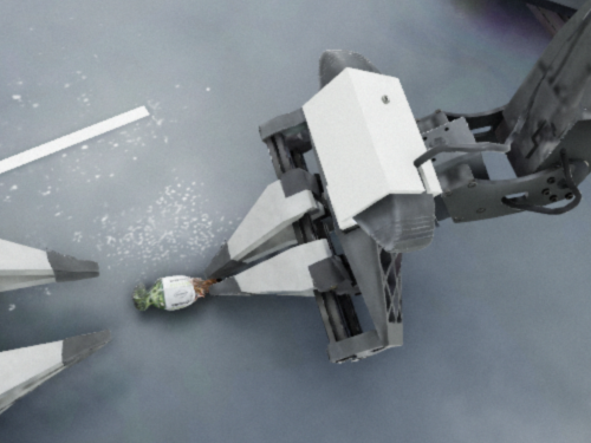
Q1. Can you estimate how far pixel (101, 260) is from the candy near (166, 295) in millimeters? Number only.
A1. 58

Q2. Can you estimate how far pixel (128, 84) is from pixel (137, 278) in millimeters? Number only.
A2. 150

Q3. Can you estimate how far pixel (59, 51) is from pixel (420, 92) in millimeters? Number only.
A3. 280

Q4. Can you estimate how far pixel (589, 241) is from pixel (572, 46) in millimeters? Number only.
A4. 215

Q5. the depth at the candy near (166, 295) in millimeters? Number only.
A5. 354

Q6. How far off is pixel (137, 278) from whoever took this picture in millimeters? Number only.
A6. 379

